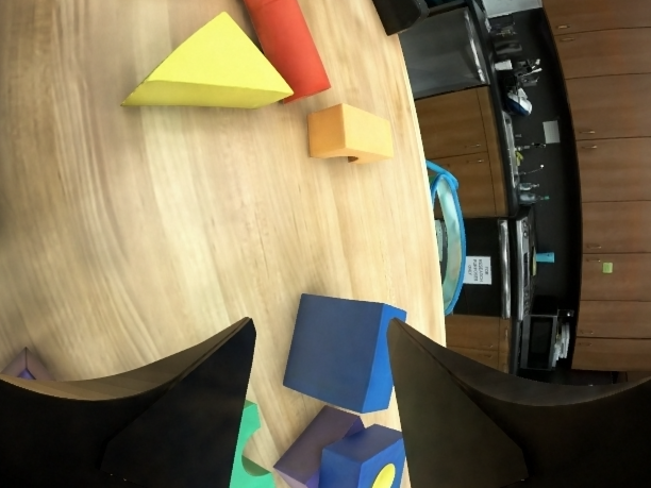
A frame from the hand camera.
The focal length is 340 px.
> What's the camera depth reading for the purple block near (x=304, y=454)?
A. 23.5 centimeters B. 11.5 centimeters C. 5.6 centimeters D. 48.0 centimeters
A. 23.5 centimeters
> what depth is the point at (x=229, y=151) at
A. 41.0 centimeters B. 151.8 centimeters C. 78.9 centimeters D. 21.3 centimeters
D. 21.3 centimeters
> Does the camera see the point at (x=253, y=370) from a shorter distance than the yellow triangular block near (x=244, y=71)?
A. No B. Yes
A. No
